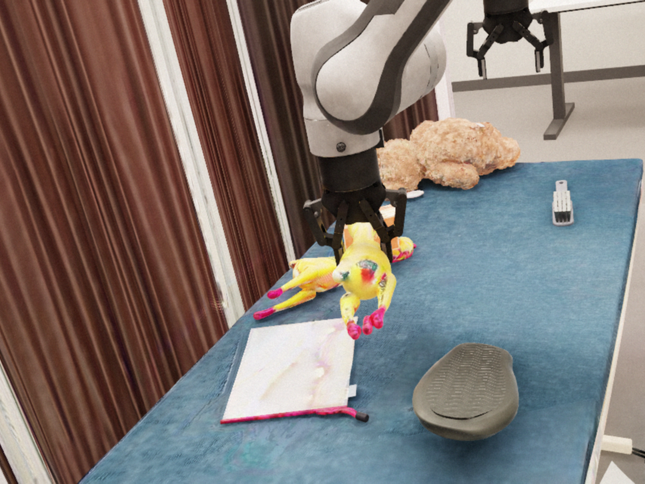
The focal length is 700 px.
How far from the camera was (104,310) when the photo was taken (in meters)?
1.205

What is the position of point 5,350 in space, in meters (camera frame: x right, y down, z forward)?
(-0.489, 0.167, 1.078)

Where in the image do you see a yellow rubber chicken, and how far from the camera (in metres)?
(355, 267), 0.879 metres

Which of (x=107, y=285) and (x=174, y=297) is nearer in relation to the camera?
(x=107, y=285)

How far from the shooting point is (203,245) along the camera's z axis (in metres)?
1.362

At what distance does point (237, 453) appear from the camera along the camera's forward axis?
2.963 ft

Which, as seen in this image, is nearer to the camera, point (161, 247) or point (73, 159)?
point (73, 159)

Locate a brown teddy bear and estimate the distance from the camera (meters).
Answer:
(424, 154), 1.602 meters

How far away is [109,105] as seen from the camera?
116.7cm

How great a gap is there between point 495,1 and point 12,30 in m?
0.769

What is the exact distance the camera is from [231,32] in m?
1.709

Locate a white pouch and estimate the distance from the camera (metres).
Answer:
[316, 383], 1.006 metres

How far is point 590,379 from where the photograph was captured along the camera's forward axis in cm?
90.5

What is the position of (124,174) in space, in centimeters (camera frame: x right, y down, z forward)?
(-34.2, -11.7, 120.8)

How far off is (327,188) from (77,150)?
0.487m

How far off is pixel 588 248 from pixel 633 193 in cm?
25.2

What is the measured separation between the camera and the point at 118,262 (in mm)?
1221

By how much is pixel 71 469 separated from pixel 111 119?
603mm

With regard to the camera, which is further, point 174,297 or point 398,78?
point 174,297

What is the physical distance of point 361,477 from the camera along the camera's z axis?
0.821 meters

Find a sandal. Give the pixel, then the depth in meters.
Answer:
(453, 387), 0.808 meters

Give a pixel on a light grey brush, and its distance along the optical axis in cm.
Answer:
(566,217), 133.9 cm
